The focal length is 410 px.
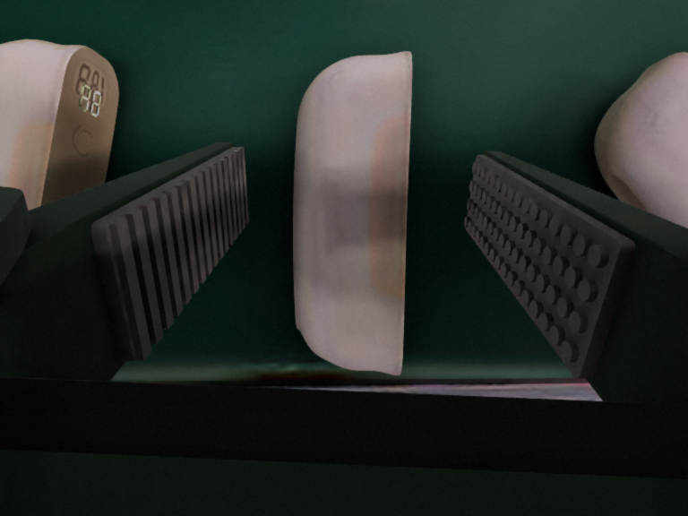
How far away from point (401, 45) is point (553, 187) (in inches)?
4.52

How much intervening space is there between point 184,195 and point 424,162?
0.113 m

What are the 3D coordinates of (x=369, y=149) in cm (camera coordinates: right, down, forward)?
(0.8, -3.5, 13.1)

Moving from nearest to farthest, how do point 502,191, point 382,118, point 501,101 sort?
point 502,191
point 382,118
point 501,101

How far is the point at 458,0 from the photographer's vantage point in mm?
161

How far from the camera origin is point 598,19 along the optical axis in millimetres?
161

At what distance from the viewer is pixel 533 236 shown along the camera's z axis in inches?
2.93

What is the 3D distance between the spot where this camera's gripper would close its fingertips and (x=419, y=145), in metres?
0.056

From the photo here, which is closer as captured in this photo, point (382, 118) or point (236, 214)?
point (236, 214)

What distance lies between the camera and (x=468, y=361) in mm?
169

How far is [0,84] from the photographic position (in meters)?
0.132

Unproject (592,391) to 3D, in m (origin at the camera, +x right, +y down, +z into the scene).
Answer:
(0.099, 0.053, 0.163)

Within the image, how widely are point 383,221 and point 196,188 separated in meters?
0.066

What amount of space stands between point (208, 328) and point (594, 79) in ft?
0.607

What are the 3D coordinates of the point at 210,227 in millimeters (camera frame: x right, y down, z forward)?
(-29, -6, 88)

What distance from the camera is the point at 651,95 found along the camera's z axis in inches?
5.22

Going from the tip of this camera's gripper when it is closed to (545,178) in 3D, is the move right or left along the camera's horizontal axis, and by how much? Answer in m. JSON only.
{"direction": "right", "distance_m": 0.036}

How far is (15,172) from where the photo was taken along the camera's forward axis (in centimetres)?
13.4

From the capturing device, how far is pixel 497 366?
0.169 meters

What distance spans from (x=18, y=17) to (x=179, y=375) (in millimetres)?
158

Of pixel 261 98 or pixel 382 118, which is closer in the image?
pixel 382 118

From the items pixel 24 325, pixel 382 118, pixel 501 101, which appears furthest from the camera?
pixel 501 101

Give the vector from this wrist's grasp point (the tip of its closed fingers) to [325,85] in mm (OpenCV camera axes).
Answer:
(-10, -34, 11)

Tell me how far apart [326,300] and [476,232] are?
53 mm

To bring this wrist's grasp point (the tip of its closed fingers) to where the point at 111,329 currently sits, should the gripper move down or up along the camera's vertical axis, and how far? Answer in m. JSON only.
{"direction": "down", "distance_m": 0.031}

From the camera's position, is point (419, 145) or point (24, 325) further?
point (419, 145)

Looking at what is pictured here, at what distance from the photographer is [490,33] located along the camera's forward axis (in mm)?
162
